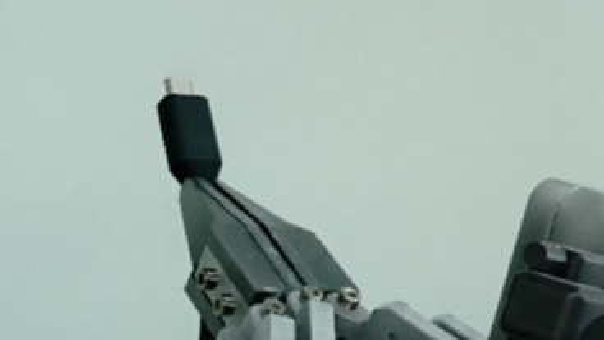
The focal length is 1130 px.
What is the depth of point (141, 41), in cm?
42.1
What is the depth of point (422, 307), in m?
0.426
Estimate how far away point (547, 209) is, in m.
0.193
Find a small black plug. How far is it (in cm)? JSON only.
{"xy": [187, 122], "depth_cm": 30.9}
